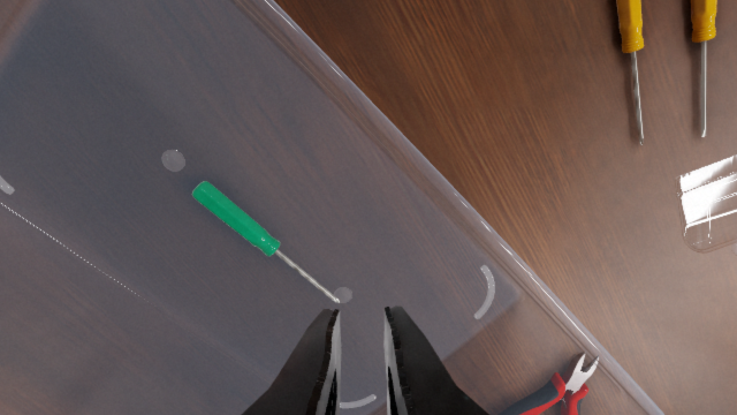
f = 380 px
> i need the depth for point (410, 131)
20.0 cm
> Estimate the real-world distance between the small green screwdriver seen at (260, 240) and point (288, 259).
2.0 cm
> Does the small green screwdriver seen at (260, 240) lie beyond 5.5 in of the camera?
yep
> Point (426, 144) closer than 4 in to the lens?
nope
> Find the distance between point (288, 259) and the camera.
21.5 cm
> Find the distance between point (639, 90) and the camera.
20.0 cm
